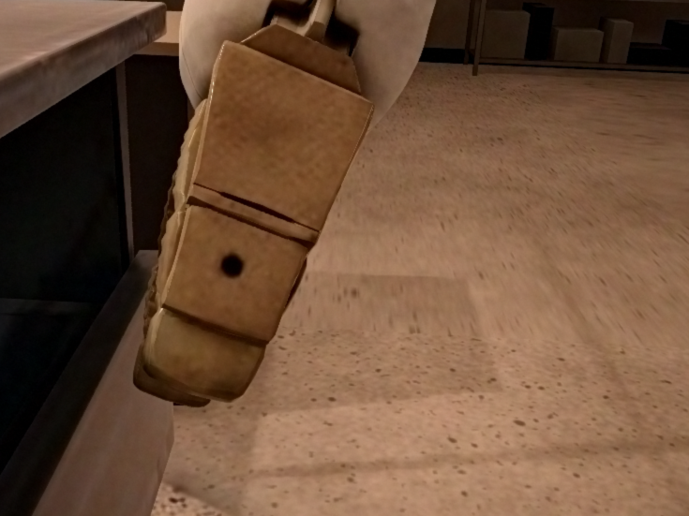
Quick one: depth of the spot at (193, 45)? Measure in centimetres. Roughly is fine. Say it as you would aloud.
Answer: twenty-four centimetres
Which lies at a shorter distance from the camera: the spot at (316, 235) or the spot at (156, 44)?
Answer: the spot at (316, 235)
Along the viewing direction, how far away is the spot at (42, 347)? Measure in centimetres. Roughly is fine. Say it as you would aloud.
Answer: forty-two centimetres
